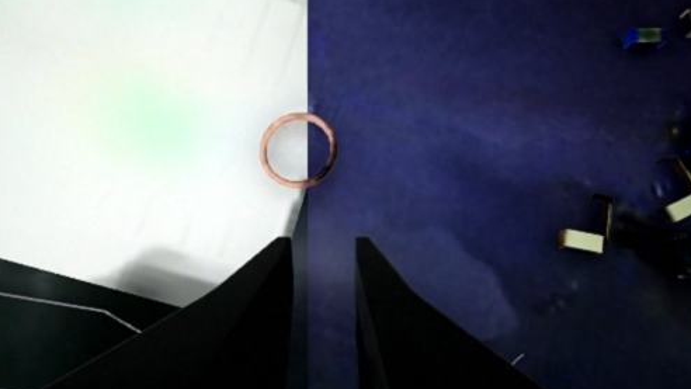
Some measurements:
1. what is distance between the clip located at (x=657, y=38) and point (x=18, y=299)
209 mm.
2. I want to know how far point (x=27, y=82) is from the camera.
158 mm.
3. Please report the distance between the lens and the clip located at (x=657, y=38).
155 mm.
